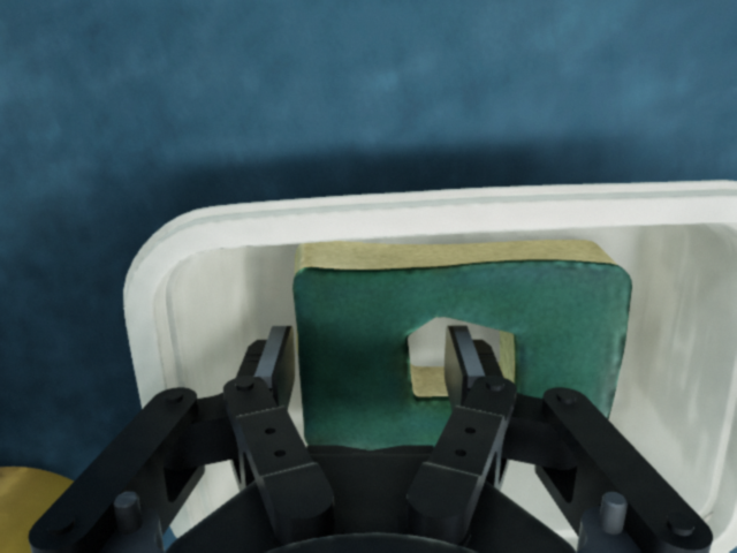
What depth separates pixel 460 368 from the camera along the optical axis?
186 mm

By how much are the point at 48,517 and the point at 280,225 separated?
0.268 feet

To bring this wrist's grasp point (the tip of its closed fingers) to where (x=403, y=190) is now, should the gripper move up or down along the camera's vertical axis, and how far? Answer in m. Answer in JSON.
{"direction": "up", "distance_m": 0.057}

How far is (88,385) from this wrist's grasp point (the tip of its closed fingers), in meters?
0.117

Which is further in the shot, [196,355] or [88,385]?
[88,385]

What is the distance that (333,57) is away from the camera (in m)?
0.202

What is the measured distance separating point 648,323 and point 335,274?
113mm

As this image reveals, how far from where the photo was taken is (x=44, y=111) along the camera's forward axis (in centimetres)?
20.9

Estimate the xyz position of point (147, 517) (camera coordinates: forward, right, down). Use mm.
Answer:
(138, -49, 53)

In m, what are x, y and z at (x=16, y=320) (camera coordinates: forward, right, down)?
(0.238, -0.134, 0.017)

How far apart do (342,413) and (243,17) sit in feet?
0.441

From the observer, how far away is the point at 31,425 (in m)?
0.255

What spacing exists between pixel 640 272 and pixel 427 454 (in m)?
0.119

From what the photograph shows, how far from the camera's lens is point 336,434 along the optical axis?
0.221 m

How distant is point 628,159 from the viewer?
21.4 centimetres

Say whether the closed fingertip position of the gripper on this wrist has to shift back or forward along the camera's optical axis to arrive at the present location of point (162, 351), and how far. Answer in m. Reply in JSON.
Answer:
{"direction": "back", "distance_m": 0.043}

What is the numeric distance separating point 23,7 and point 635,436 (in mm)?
257

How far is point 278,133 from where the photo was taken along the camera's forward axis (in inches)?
8.32

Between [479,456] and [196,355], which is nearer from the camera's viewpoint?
[479,456]

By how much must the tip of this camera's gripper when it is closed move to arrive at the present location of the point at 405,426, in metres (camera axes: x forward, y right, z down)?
(0.001, 0.013, 0.026)

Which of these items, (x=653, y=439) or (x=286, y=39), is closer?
(x=286, y=39)

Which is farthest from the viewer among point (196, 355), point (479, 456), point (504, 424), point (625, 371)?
point (625, 371)

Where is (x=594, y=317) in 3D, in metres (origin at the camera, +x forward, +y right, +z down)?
(0.201, 0.073, 0.013)

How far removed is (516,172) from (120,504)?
0.158 metres

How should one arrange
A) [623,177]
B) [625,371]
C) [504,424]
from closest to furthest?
1. [504,424]
2. [623,177]
3. [625,371]

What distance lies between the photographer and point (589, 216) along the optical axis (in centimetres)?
15.7

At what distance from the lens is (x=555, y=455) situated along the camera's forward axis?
0.169 m
